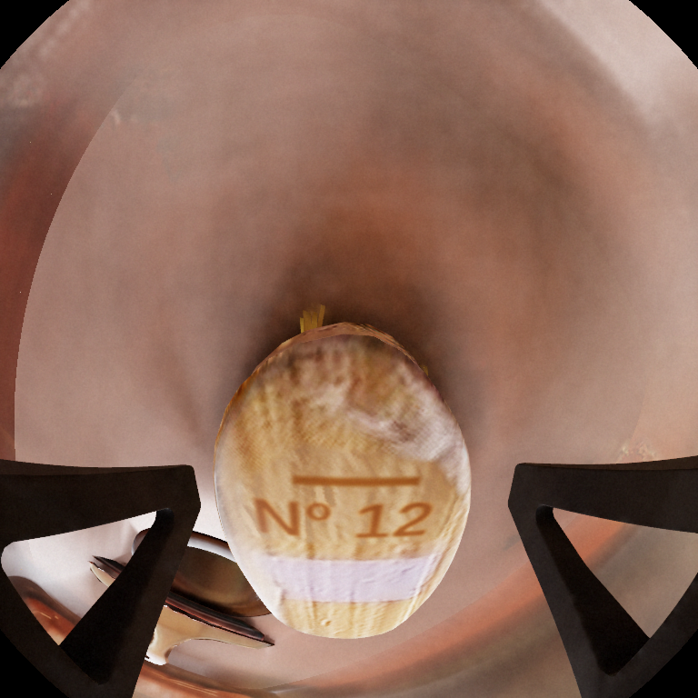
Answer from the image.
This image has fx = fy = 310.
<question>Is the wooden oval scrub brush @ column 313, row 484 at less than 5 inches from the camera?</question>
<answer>Yes.</answer>
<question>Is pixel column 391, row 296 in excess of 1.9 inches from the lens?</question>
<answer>Yes.</answer>
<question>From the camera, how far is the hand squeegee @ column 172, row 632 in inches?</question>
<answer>4.3 inches.</answer>
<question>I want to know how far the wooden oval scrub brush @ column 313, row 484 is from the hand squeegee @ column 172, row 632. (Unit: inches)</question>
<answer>7.5 inches.</answer>
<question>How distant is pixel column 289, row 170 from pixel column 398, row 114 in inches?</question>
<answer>1.1 inches.</answer>
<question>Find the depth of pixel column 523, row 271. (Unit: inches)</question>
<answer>2.7 inches.</answer>
